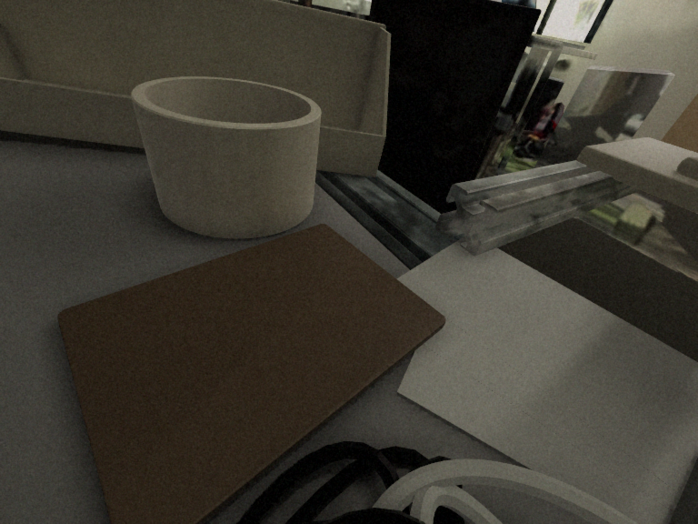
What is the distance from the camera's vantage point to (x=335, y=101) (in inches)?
10.63

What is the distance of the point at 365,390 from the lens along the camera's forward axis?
0.317ft

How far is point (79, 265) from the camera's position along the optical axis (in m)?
0.121

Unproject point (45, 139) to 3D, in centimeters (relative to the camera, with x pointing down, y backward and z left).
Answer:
(-7.7, -19.5, 19.2)

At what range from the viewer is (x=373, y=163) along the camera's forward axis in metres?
0.219

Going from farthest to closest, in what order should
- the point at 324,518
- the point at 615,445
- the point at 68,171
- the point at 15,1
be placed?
the point at 15,1 → the point at 68,171 → the point at 615,445 → the point at 324,518

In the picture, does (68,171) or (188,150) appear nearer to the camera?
(188,150)

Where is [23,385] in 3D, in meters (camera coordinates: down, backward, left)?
(0.034, -0.085, 0.090)

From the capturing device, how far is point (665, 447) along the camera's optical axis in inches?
3.89

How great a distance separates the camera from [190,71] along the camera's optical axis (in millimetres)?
245

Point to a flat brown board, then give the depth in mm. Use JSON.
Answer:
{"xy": [264, 366], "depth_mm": 95}

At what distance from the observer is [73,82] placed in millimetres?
243

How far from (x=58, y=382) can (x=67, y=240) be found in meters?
0.071

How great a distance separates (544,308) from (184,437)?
14.8cm

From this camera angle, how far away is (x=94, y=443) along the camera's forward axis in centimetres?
7.3

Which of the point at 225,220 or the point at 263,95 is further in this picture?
the point at 263,95

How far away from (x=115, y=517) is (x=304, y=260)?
0.095m

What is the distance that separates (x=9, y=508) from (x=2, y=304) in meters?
0.068
